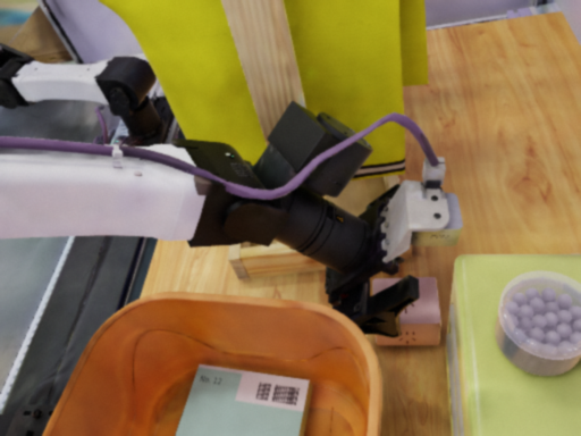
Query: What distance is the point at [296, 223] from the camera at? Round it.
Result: About 42 cm.
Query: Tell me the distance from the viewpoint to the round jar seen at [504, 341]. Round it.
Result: About 33 cm.
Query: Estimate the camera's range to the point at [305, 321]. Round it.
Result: About 44 cm.
